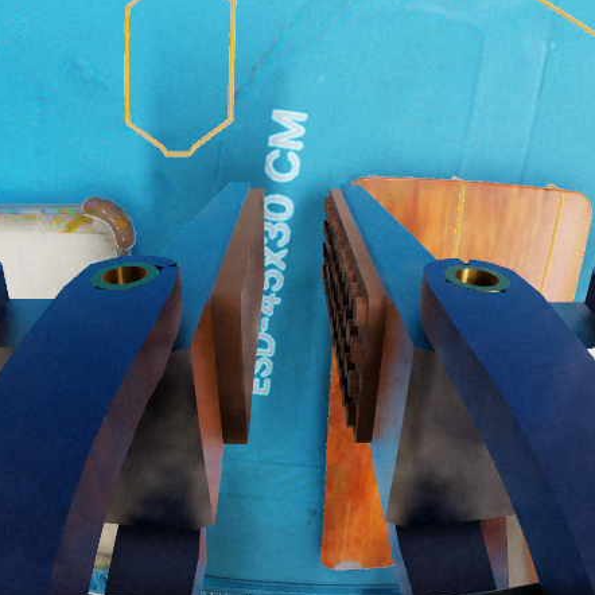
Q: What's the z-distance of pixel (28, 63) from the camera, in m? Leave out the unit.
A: 0.115
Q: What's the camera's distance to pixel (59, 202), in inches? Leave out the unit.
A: 5.2
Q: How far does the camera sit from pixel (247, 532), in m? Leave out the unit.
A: 0.191
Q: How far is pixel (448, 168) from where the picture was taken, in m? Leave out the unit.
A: 0.131
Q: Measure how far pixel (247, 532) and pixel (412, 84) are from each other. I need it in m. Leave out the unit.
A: 0.179
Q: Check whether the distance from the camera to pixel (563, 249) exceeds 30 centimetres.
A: No
